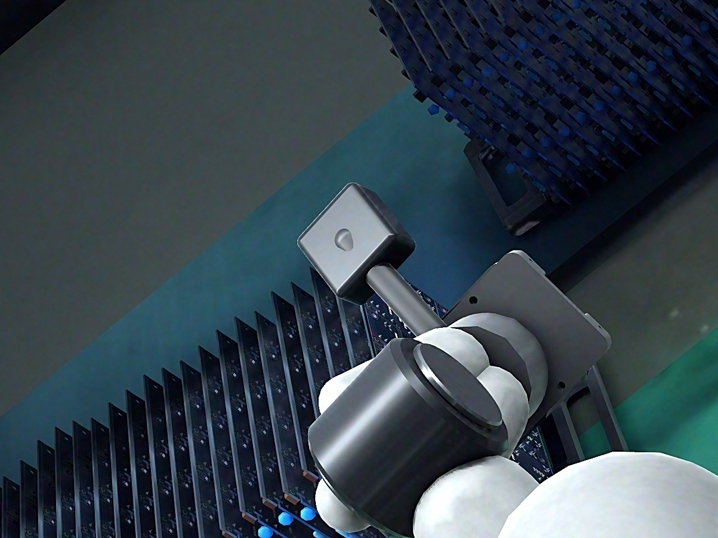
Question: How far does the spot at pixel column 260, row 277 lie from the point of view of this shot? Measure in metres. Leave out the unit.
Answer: 1.95

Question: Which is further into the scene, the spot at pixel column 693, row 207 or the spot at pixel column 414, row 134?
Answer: spot at pixel column 414, row 134

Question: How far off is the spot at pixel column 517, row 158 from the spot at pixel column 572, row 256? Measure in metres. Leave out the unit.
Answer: 0.09

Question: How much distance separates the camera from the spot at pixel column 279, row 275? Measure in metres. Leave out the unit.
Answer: 1.93

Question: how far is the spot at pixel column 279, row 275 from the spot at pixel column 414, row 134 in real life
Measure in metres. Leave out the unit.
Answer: 0.17

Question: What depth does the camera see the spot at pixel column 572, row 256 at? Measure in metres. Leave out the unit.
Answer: 1.69

